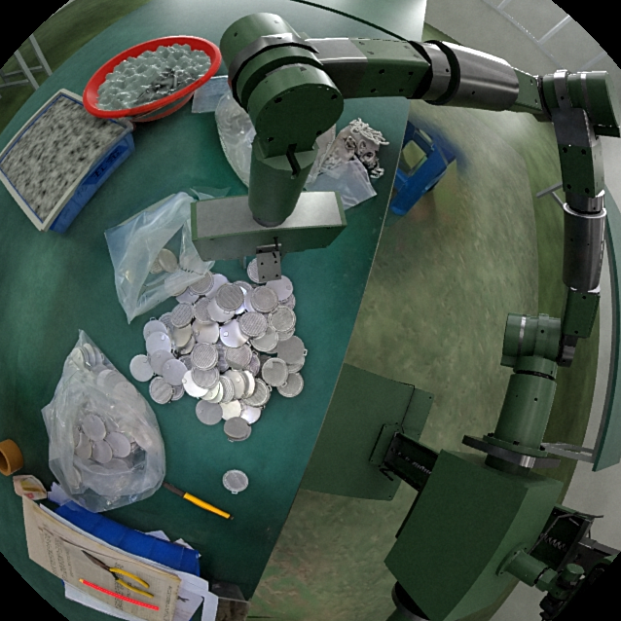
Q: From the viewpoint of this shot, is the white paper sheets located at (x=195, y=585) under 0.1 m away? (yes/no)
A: No.
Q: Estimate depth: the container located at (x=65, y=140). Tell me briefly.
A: Looks like 0.284 m.
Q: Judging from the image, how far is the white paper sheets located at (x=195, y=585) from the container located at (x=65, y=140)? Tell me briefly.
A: About 0.799 m, straight-line.
